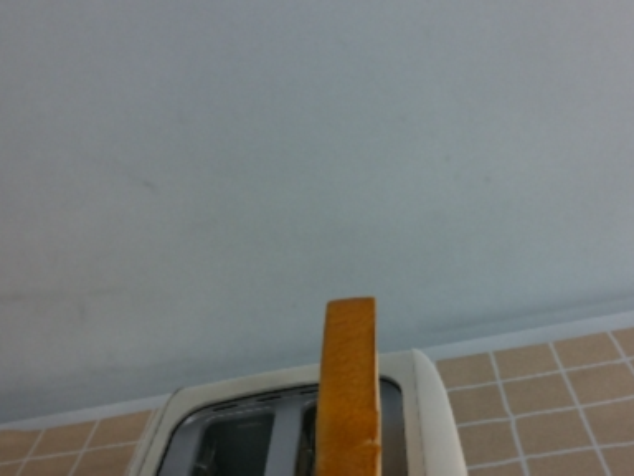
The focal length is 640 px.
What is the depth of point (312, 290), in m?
0.521
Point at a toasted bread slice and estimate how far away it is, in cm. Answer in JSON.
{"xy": [359, 443], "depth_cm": 16.6}
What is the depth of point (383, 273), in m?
0.516
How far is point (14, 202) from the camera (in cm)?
48.1
